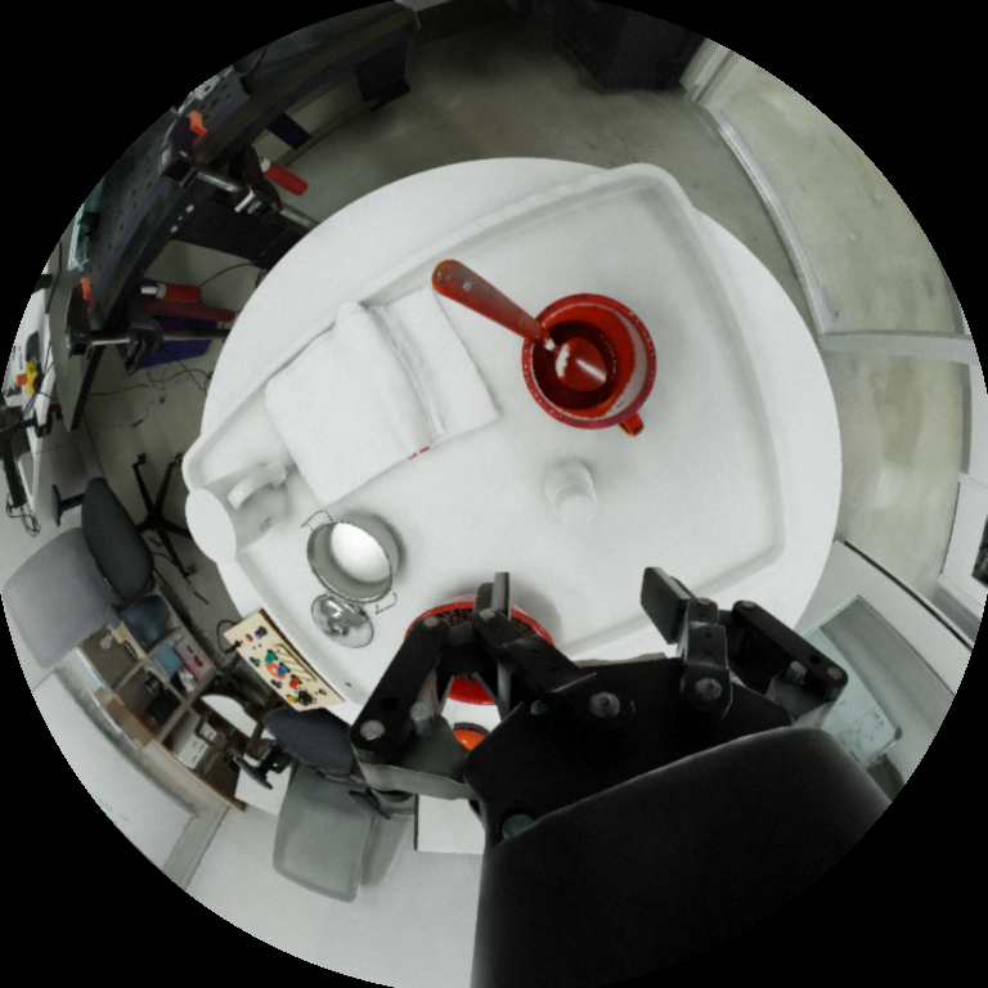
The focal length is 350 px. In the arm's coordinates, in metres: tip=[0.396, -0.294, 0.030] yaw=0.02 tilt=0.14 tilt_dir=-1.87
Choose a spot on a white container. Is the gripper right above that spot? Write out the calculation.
White container: at (578, 485)
Spot straight below the gripper: (557, 507)
Offset right in the picture: about 0.016 m
Offset up in the picture: about 0.016 m
Picture right, in the arm's axes = (cos(yaw), sin(yaw)) = (cos(0.02), sin(0.02)) = (1.000, 0.020)
Picture up, in the arm's axes = (-sin(yaw), cos(yaw)) = (-0.020, 1.000)
Move = offset right * picture right + offset up * picture up = 0.016 * (1.000, 0.020) + 0.016 * (-0.020, 1.000) = (0.016, 0.016) m
Target = tip + move = (0.396, -0.294) + (0.016, 0.016) = (0.412, -0.278) m
Length of the move = sqrt(0.016^2 + 0.016^2) = 0.023 m
Lined up (within 0.02 m)? 0.023 >= 0.02, so no
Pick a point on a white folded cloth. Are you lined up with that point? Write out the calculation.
White folded cloth: at (355, 436)
Spot straight below the gripper: (557, 507)
Offset right in the picture: about -0.179 m
Offset up in the picture: about 0.048 m
Picture right, in the arm's axes = (cos(yaw), sin(yaw)) = (cos(0.02), sin(0.02)) = (1.000, 0.020)
Picture up, in the arm's axes = (-sin(yaw), cos(yaw)) = (-0.020, 1.000)
Move = offset right * picture right + offset up * picture up = -0.179 * (1.000, 0.020) + 0.048 * (-0.020, 1.000) = (-0.180, 0.044) m
Target = tip + move = (0.396, -0.294) + (-0.180, 0.044) = (0.216, -0.250) m
Length of the move = sqrt((-0.180)^2 + 0.044^2) = 0.185 m
Lined up (within 0.02 m)? 0.185 >= 0.02, so no
